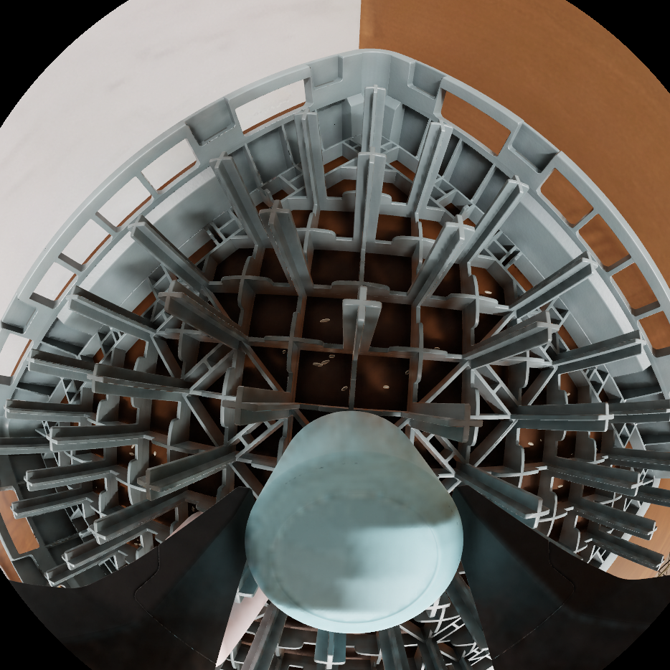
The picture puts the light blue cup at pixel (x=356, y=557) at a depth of 51 mm.
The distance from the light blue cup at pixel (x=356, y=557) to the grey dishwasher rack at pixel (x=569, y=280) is 157 mm.
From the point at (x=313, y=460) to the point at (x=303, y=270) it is 114 mm.
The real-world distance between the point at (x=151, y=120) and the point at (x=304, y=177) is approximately 173 mm.
